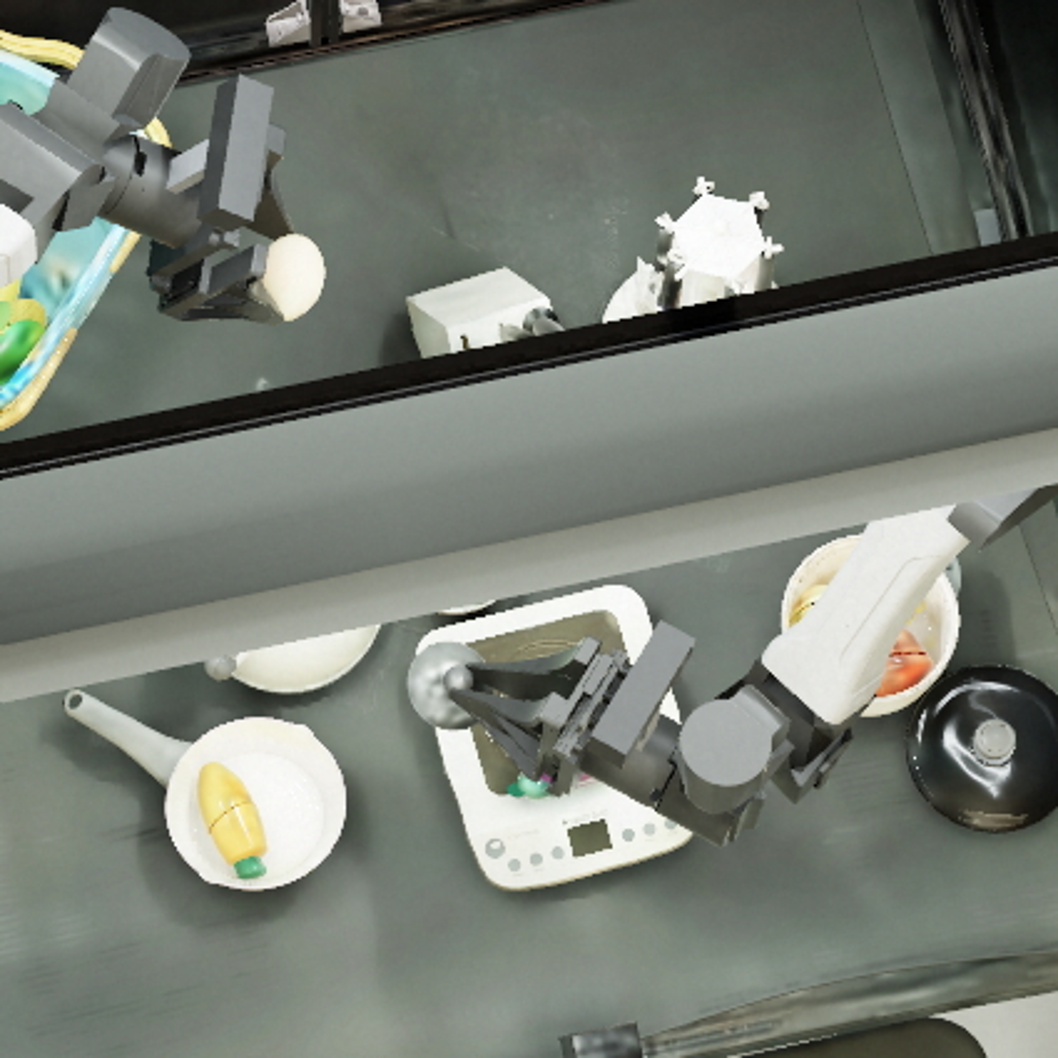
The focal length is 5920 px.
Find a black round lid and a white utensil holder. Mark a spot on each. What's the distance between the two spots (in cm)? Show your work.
Black round lid: pixel (999, 718), depth ≈ 393.8 cm
White utensil holder: pixel (710, 225), depth ≈ 382.6 cm
Gap in the image plane ≈ 37.0 cm
Depth gap = 393.8 - 382.6 = 11.2 cm
Straight-line distance = √(gap in the image plane² + depth gap²) = √(37.0² + 11.2²) = 38.7 cm
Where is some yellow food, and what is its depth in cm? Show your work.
Pixel: (245, 827)
Edge pixels: (229, 809), (253, 880)
Apparent span = √((253 - 229)² + (880 - 809)²) = 75 px
True span ≈ 4.9 cm
Distance = focal length · true span / apparent span = 5920 · 4.9 / 75 = 386.8 cm
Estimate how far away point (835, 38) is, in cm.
409.4
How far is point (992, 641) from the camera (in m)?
3.967
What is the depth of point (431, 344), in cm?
393.5
